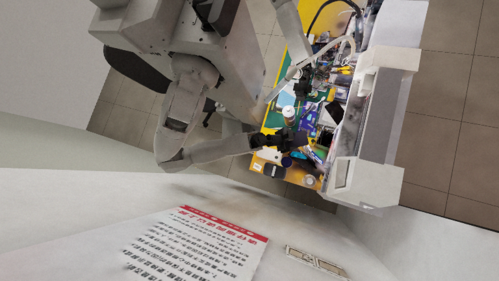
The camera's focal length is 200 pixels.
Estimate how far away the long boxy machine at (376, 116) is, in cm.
65.8
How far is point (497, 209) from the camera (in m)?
1.449
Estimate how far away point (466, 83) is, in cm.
164.1
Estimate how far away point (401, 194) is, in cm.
161.1
